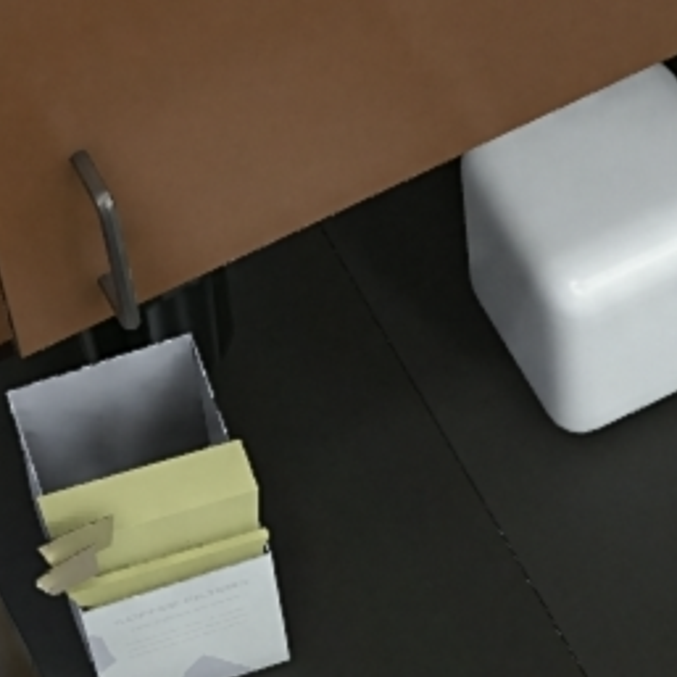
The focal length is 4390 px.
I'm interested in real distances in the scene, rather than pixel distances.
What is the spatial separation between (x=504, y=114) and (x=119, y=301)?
246 millimetres

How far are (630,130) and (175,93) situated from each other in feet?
1.98

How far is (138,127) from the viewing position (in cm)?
219.2

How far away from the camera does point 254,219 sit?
2.31 m

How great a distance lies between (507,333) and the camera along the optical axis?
283.1cm

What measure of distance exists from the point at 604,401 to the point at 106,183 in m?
0.65

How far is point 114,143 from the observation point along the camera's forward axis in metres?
2.19

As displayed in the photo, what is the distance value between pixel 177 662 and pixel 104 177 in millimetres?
586

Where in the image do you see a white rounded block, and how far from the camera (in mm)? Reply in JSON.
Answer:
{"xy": [649, 251], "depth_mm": 2687}

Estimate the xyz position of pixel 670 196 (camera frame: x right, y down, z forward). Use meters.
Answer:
(0.204, -0.088, 2.702)

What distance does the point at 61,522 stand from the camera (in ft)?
8.51

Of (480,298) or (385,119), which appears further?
(480,298)

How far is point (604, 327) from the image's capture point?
106.76 inches

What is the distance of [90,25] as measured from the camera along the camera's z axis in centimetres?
210.1

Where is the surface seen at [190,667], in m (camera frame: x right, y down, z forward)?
(-0.092, 0.206, 2.739)

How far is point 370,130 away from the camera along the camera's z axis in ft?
7.54
